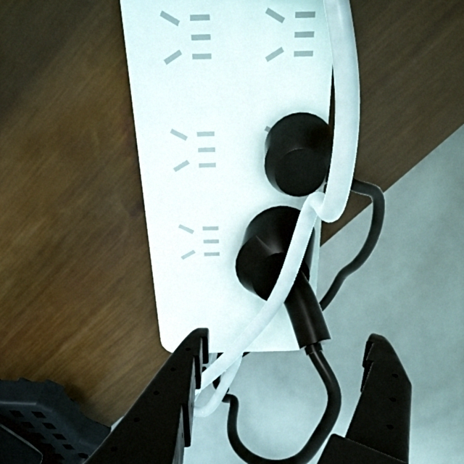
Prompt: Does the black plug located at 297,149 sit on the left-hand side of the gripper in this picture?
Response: No.

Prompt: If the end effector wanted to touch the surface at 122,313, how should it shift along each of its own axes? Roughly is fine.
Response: In the end effector's frame, the offset from the fingertips to the surface at 122,313 is 7 centimetres to the left, 5 centimetres down and 7 centimetres forward.

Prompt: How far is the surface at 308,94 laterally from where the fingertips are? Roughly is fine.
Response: 2 centimetres to the right to line up with the surface at 308,94.

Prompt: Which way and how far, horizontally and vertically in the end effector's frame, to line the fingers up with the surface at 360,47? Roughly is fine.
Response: The in-plane displacement from the gripper axis to the surface at 360,47 amounts to 5 centimetres to the right and 9 centimetres up.

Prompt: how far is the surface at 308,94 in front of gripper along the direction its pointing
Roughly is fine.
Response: About 5 centimetres.

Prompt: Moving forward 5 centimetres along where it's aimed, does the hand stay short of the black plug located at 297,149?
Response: No.

